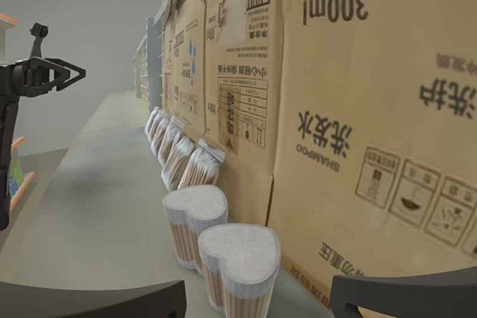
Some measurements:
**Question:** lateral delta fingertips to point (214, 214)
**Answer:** 2.7 cm left.

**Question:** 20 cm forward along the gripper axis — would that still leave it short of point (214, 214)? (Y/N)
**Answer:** N.

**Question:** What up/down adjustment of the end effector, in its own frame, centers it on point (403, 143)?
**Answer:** 6.2 cm up.

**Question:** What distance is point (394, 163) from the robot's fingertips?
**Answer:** 9.1 cm.

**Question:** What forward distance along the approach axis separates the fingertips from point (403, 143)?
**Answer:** 1.1 cm.

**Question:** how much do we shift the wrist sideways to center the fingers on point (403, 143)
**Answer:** 7.4 cm right.

